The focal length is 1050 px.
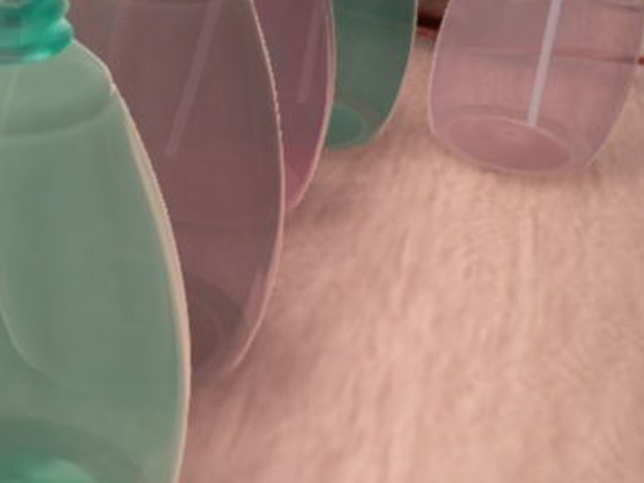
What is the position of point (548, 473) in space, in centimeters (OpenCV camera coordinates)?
(6.2, 6.4, 29.1)

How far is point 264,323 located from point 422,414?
0.196 ft

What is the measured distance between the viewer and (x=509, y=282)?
37.8cm

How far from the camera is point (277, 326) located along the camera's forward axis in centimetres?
33.2

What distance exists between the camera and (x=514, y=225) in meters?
0.42

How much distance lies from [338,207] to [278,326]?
0.09 metres

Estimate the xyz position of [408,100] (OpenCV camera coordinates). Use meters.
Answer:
(0.041, -0.067, 0.512)

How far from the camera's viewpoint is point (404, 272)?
0.37 meters

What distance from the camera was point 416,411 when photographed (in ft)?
1.00

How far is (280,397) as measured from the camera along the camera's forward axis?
0.30 m

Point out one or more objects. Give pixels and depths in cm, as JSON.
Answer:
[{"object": "pink spray bottle", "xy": [543, 100], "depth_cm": 42.7}]

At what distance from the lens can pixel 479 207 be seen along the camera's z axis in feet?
1.39

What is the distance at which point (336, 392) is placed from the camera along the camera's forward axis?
1.007 ft
